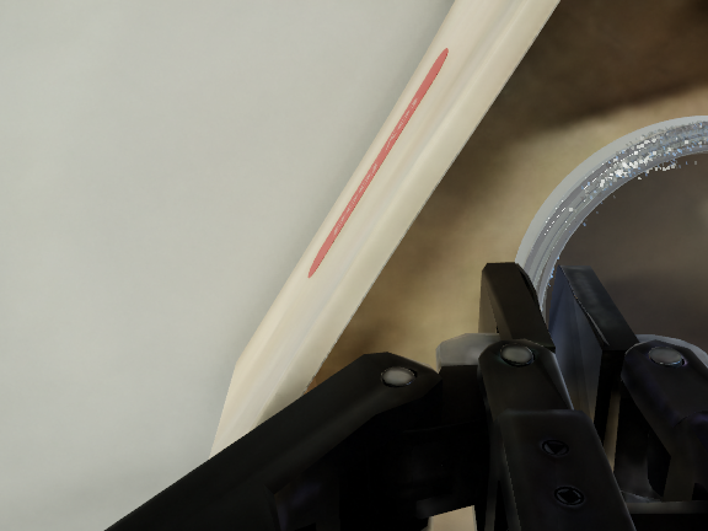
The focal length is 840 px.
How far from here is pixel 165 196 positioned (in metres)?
0.194

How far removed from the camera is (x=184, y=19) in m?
0.180

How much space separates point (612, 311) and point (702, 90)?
63mm

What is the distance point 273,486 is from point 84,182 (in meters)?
0.119

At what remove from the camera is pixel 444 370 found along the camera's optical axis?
0.431 feet

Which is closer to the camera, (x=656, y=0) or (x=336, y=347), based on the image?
(x=656, y=0)

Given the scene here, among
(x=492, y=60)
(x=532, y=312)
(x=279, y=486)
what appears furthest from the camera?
(x=532, y=312)

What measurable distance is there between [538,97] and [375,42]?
0.037m

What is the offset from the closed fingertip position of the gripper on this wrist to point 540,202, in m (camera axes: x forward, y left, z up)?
(0.017, -0.005, 0.024)

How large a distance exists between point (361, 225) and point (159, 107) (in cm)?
6.9

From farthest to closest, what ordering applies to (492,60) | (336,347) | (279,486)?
(336,347), (492,60), (279,486)

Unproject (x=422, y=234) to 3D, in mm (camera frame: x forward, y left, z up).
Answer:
(191, -15, 7)

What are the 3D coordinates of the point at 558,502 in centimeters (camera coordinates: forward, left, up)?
(8.6, -2.1, -2.4)

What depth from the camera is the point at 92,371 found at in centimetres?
21.0

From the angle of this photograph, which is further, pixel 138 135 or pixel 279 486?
pixel 138 135

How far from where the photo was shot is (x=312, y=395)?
11.5cm

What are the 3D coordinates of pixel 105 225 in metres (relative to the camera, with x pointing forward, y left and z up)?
(0.197, 0.057, 0.009)

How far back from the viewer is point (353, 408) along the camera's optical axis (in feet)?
0.369

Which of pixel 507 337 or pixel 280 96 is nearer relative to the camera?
pixel 507 337

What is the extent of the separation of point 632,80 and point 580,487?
0.115 metres

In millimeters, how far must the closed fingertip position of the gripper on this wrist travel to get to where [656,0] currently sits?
69

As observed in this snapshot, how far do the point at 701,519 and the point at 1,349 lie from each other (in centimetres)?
16.9

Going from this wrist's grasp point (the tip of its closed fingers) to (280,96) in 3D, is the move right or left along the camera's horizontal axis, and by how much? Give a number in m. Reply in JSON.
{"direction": "left", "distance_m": 0.052}

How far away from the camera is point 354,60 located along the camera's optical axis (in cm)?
18.3

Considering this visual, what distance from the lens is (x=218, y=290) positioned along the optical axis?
202 millimetres

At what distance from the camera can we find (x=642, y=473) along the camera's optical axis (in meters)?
0.126

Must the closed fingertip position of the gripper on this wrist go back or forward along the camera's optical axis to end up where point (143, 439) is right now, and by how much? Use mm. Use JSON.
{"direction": "forward", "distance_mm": 45}
